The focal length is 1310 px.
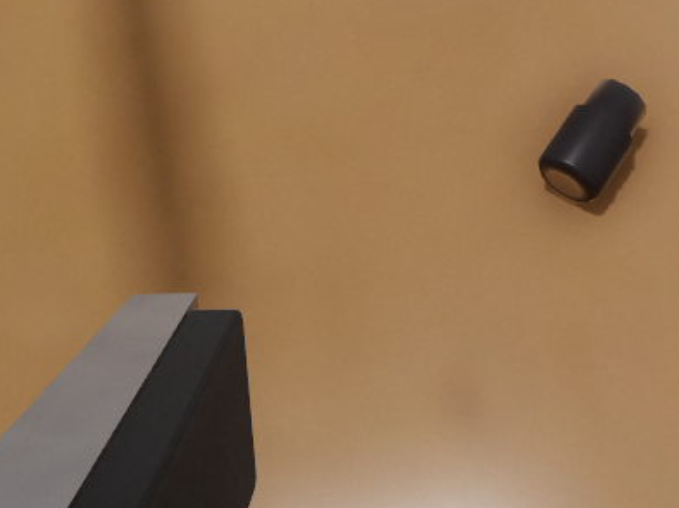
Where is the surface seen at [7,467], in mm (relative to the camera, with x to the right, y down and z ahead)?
(-15, 10, 60)

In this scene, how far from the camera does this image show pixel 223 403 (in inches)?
2.93

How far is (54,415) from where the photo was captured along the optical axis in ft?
0.215

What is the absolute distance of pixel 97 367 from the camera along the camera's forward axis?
0.071 meters

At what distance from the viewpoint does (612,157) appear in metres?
0.144

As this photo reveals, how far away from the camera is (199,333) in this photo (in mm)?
77

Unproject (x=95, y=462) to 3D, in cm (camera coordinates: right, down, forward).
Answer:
(-1.1, 1.0, 6.0)

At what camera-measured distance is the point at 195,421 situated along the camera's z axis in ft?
0.221

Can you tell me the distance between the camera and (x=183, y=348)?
75 mm

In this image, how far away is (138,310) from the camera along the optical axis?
8.0cm

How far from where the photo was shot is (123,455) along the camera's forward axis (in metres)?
0.062

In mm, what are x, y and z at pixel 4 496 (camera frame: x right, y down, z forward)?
(-14, 11, 57)
